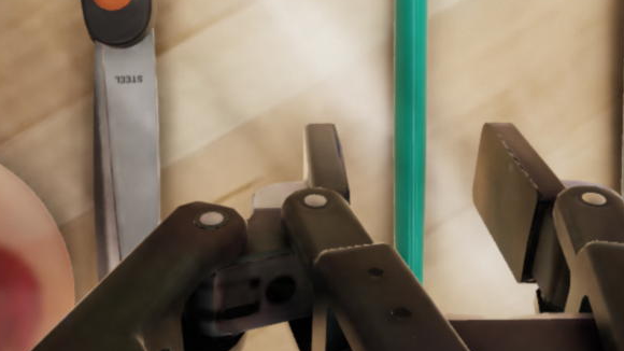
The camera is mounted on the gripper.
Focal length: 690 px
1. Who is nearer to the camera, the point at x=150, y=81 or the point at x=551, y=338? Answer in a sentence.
Measured from the camera, the closer of the point at x=150, y=81 and the point at x=551, y=338 is the point at x=551, y=338.
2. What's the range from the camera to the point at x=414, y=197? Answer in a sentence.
The depth of the point at x=414, y=197 is 6.9 in.
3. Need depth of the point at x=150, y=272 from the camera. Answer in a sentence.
The point at x=150, y=272 is at a depth of 4.0 in.
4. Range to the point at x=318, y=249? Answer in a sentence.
Along the camera's viewing axis, the point at x=318, y=249 is 4.2 in out.
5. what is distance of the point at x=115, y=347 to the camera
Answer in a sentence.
The photo places the point at x=115, y=347 at a depth of 3.4 in.
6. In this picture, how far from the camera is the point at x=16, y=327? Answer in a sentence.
Measured from the camera, the point at x=16, y=327 is 5.3 in away.
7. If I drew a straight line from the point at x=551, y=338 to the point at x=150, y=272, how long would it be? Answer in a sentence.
The vector from the point at x=551, y=338 to the point at x=150, y=272 has a length of 2.3 in.
